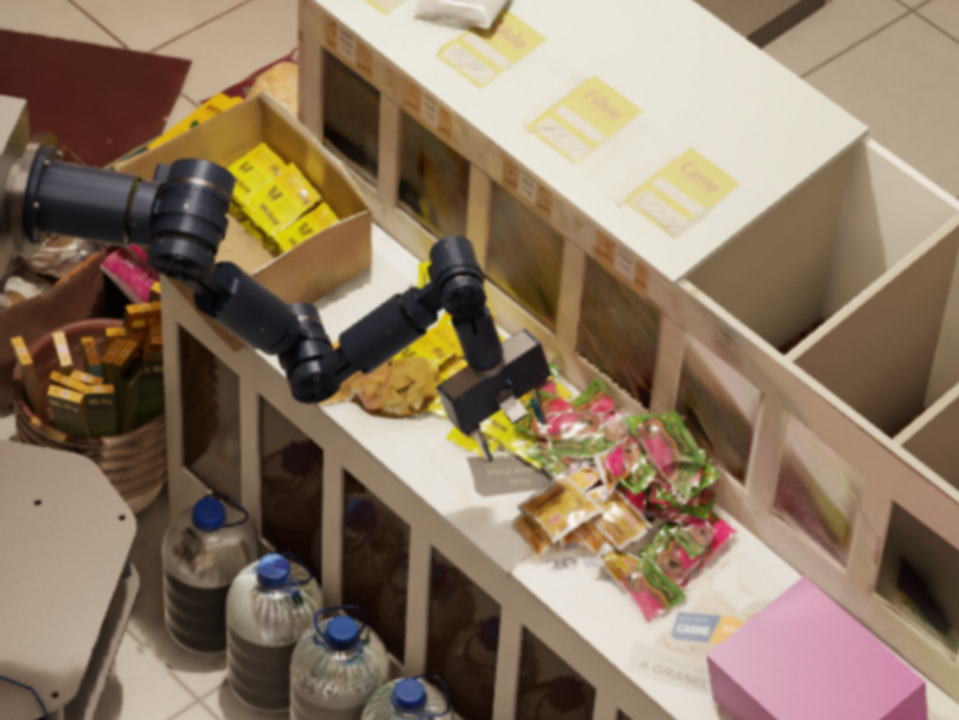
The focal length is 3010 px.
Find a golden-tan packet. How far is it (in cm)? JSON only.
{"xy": [565, 513], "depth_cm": 449.3}
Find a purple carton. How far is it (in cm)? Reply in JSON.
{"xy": [801, 644], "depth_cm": 424.1}
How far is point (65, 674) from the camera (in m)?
4.625
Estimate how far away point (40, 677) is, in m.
4.617
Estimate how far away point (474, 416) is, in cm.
438.2
